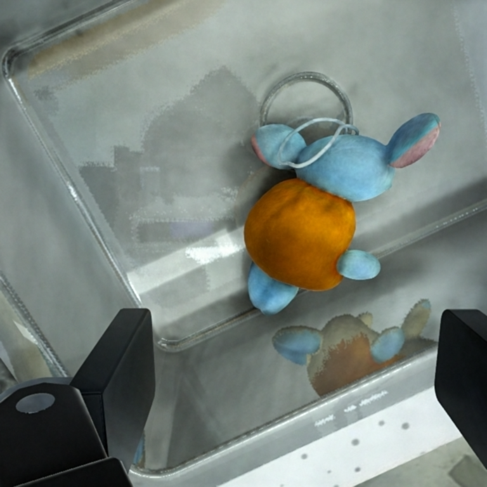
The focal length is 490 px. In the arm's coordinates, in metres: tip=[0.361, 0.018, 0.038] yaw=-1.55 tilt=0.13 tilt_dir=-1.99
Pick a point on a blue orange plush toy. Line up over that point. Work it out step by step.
Blue orange plush toy: pixel (318, 221)
Where the gripper would land: (250, 249)
Error right in the image ≈ 0.023 m
Error up in the image ≈ 0.015 m
Image right, in the arm's axes = (cos(yaw), sin(yaw)) = (cos(-1.55), sin(-1.55)) = (0.021, -1.000)
Image up, in the arm's axes = (-sin(yaw), cos(yaw)) = (1.000, 0.021)
Move = error right × image right + error up × image up = 0.023 × (0.021, -1.000) + 0.015 × (1.000, 0.021) = (0.015, -0.023) m
New position = tip + move = (0.361, 0.018) + (0.015, -0.023) = (0.376, -0.005) m
Distance to move = √(0.015² + (-0.023)²) = 0.027 m
Lined up before the move (within 0.02 m)? 0.027 ≥ 0.02, so no
